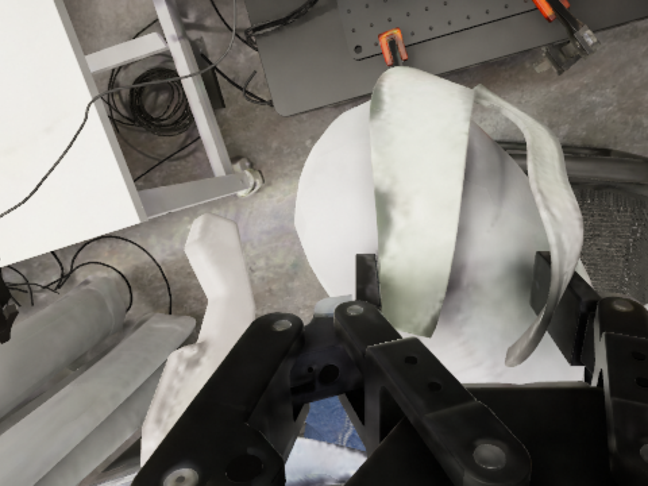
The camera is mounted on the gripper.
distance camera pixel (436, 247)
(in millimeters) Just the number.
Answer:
157
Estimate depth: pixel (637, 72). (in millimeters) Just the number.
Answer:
1281
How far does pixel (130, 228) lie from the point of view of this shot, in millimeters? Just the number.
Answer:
1618
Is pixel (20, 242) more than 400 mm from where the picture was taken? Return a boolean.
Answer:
true
